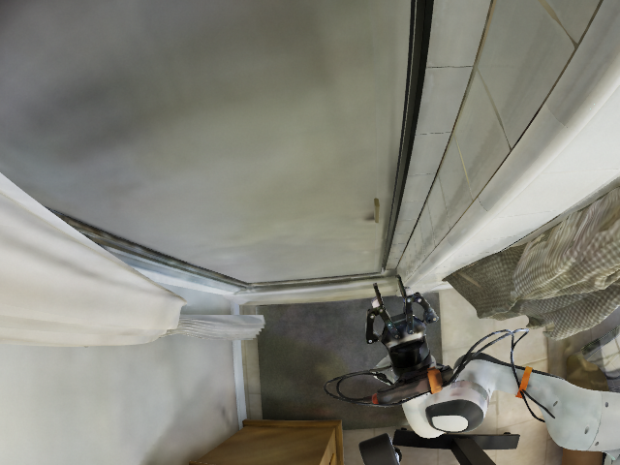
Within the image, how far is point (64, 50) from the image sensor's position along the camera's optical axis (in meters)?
0.157

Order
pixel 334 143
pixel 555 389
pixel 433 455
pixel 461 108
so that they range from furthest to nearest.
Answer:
1. pixel 433 455
2. pixel 555 389
3. pixel 334 143
4. pixel 461 108

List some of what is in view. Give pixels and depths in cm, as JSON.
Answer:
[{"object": "checked cloth", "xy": [580, 256], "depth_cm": 27.6}]

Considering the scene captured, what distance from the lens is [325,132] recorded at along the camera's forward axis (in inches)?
12.27

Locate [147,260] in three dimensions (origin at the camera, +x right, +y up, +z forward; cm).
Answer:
(-42.3, -7.2, 74.5)

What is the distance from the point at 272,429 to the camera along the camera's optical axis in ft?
4.080

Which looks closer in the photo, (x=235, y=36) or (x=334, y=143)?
(x=235, y=36)

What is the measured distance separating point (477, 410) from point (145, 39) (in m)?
0.652

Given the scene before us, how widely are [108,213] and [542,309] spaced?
790mm

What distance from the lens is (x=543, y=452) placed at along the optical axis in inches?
40.43

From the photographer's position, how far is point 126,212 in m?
0.478

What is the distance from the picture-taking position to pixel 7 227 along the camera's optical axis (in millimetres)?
88

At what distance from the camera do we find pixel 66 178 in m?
0.338

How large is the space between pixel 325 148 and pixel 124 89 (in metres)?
0.218

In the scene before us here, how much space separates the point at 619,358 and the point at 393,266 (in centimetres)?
106.0

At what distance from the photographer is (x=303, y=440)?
3.585 feet

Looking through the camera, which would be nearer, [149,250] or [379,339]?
[379,339]

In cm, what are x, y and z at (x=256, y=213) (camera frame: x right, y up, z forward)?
(-9.2, 3.2, 53.0)
